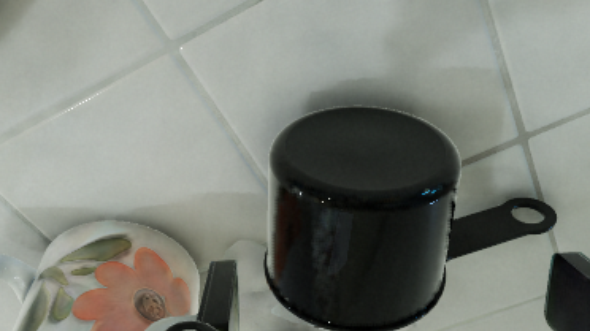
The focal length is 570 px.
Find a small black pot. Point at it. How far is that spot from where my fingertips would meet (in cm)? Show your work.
Where the fingertips would meet: pixel (382, 267), depth ≈ 17.2 cm
Small black pot: pixel (375, 254), depth ≈ 19.7 cm
Forward = object depth - fingertip depth = 19.7 - 17.2 = 2.5 cm
Right of the fingertips ≈ 0.2 cm
Down from the fingertips ≈ -0.2 cm
Straight-line distance = √(forward² + right² + down²) = √(2.5² + 0.2² + (-0.2)²) = 2.5 cm
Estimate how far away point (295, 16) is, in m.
0.22
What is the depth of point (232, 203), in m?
0.27
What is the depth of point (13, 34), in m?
0.22
